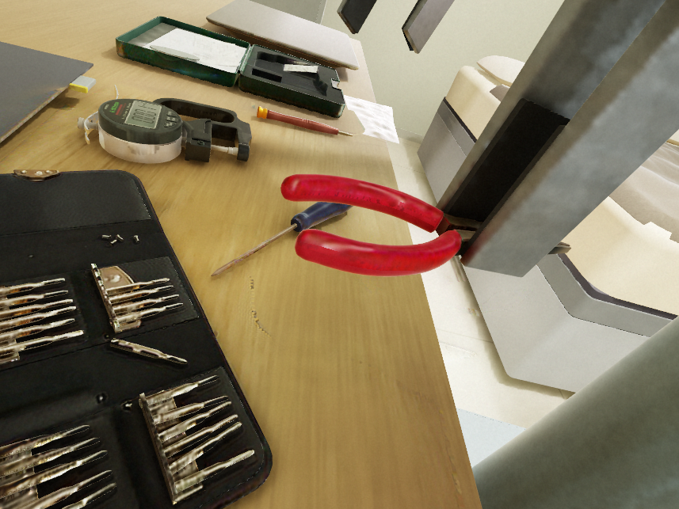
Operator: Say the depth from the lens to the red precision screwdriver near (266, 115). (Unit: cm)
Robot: 39.2 cm.
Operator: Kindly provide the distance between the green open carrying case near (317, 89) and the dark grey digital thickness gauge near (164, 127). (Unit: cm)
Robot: 30.8 cm.
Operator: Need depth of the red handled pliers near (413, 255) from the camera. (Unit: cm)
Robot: 11.8 cm.
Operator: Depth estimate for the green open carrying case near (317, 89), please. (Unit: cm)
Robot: 52.2 cm.
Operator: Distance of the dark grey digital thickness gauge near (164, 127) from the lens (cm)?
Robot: 26.2 cm.
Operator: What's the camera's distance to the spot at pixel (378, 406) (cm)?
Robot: 17.7 cm.
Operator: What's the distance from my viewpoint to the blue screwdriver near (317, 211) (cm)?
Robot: 26.4 cm.
